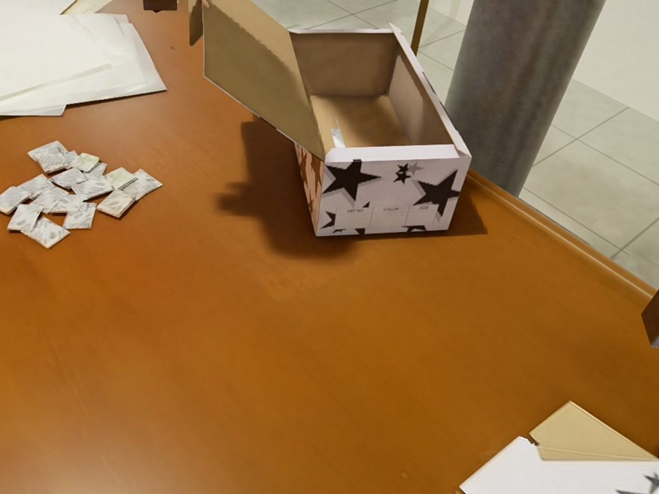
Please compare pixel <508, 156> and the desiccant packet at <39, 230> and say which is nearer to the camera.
The desiccant packet at <39, 230>.
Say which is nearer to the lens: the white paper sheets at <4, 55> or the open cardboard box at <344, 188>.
The open cardboard box.
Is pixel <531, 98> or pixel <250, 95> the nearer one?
Pixel <250, 95>.
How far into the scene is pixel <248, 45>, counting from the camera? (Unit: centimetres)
58.9 centimeters.
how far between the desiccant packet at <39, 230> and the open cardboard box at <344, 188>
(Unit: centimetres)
31.8 centimeters.
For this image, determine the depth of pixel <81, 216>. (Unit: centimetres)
60.9 centimeters.
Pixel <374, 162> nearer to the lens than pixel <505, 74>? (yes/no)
Yes.
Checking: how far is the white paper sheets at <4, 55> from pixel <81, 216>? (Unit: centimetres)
35.0 centimeters.
